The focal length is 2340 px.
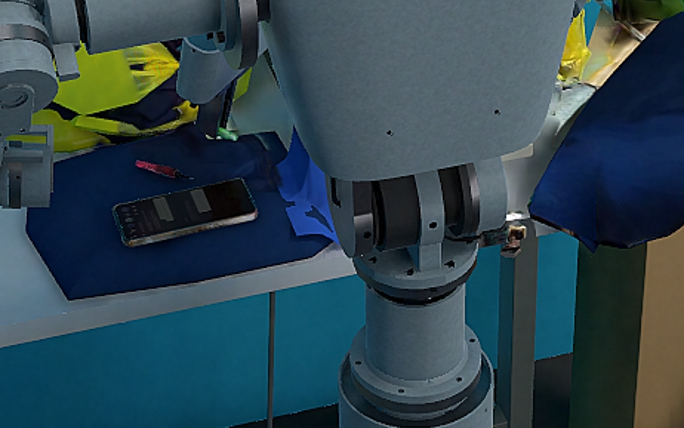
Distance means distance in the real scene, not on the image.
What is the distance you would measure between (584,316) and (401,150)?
1258 mm

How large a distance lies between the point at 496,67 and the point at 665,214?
0.76m

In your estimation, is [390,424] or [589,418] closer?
[390,424]

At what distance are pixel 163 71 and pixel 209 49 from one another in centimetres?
27.1

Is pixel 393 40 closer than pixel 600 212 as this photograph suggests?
Yes

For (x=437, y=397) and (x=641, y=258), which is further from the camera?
(x=641, y=258)

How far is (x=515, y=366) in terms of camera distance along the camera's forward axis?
3301 mm

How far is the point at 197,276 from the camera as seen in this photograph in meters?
2.73

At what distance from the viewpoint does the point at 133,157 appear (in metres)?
2.88

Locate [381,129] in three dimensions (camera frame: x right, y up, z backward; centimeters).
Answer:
(3.5, 7.6, -209.7)

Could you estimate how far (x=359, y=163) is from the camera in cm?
211.9

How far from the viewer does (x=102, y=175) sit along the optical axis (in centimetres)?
285.2

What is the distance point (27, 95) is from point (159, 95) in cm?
95.0

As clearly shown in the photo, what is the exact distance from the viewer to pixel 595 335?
329.0 centimetres

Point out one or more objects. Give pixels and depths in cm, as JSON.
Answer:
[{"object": "navy fabric", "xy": [649, 169], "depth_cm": 279.7}, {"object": "black smartphone", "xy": [162, 215], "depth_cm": 276.0}]

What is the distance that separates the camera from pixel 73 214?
9.152 feet

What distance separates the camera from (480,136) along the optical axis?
2.13m

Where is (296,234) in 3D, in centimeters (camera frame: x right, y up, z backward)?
(-5.3, -2.4, -274.1)
